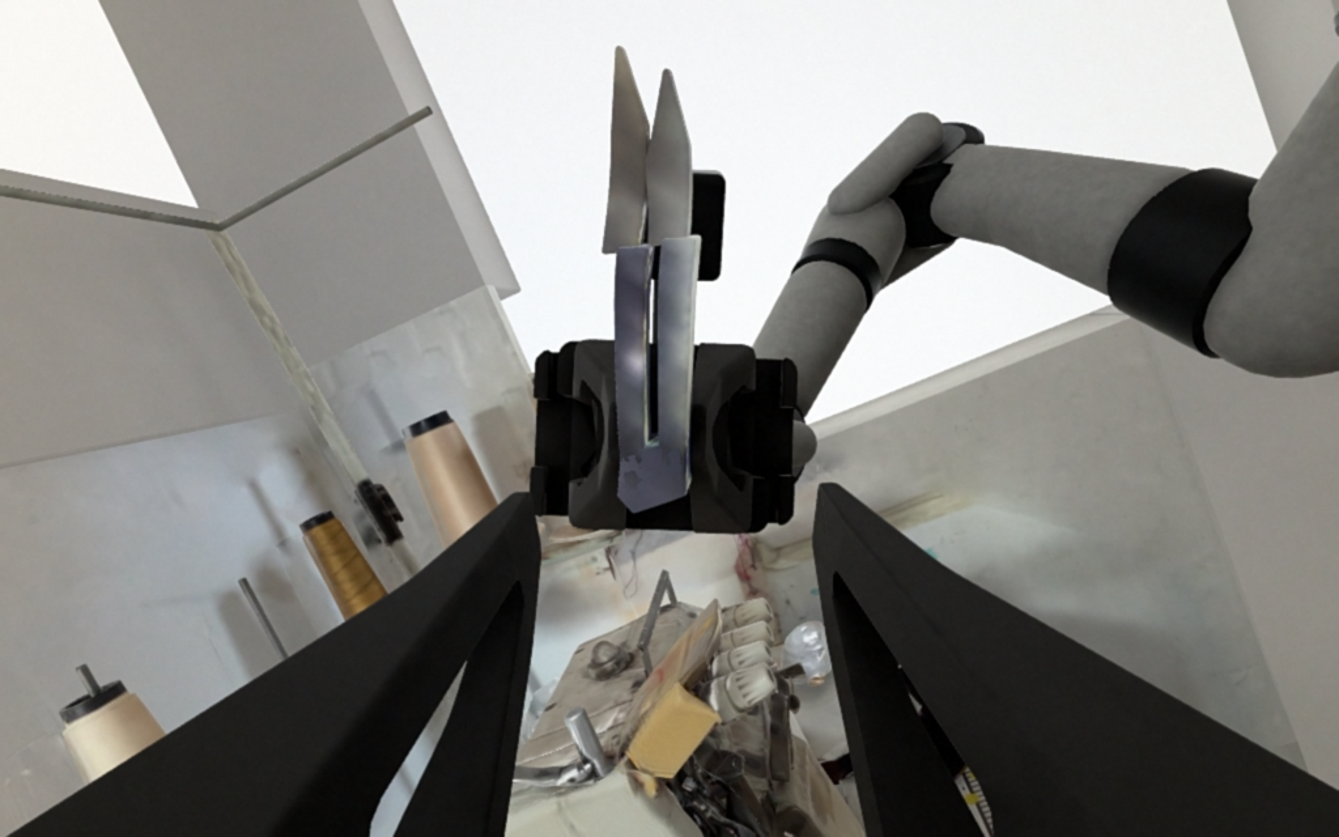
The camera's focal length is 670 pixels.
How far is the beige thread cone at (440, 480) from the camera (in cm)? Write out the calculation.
Real size ≈ 6.4 cm
Opposite edges: (421, 490), (477, 462)
Size in the image = √((477 − 421)² + (490 − 462)²) = 63 px
Depth = focal length × real size / size in the image = 670 × 6.4 / 63 = 68.1 cm
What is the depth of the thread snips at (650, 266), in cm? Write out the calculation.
Real size ≈ 9.6 cm
Opposite edges: (640, 511), (657, 102)
Size in the image = √((657 − 640)² + (511 − 102)²) = 409 px
Depth = focal length × real size / size in the image = 670 × 9.6 / 409 = 15.7 cm
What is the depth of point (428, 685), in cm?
6.9
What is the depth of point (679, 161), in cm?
14.5
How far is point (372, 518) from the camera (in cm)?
74.7
